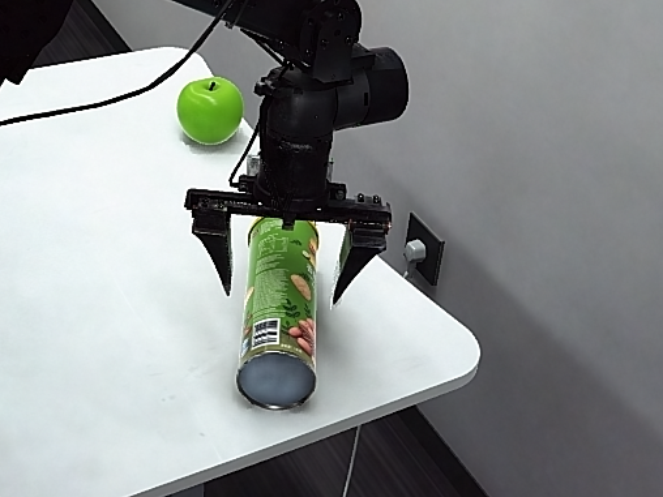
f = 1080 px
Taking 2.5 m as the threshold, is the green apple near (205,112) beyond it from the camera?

No.

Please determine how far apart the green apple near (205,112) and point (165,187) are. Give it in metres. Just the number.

0.10

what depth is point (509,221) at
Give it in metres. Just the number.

1.48

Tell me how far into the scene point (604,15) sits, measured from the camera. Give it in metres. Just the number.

1.22

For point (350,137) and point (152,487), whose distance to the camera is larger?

point (350,137)

